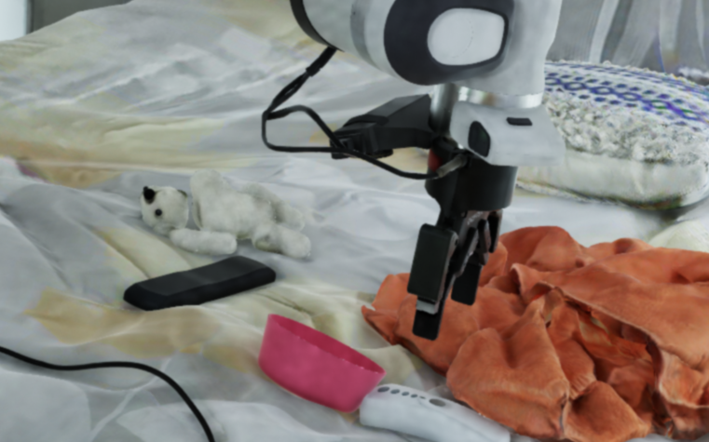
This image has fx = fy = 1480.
[request] Which object lies further away from the lens, the white remote @ (404,412) or the white teddy bear @ (265,224)?
a. the white teddy bear
b. the white remote
[reply] a.
[request] Which object lies further away from the lens, pixel (138,383) or pixel (397,27)?
a. pixel (138,383)
b. pixel (397,27)
[reply] a.
[request] Which object lies further away from the lens, the pinkish-red bowl @ (323,360) or the black bar @ (179,287)?
a. the pinkish-red bowl
b. the black bar
[reply] b.
[request] Which object lies further away from the lens, pixel (156,221) or the black cable @ (174,387)?
a. the black cable @ (174,387)
b. pixel (156,221)
[reply] b.
